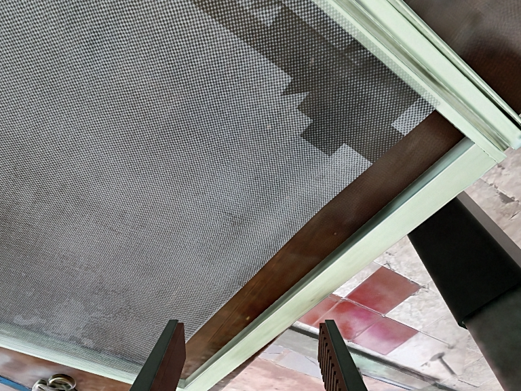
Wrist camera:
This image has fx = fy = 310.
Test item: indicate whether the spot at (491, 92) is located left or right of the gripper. right
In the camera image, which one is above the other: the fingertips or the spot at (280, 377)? the fingertips
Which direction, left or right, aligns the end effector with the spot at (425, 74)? right
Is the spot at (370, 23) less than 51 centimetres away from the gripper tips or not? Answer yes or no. yes
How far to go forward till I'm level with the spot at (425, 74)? around 17 centimetres
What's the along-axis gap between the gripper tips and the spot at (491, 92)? around 16 centimetres
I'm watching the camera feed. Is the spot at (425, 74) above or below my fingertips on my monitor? above
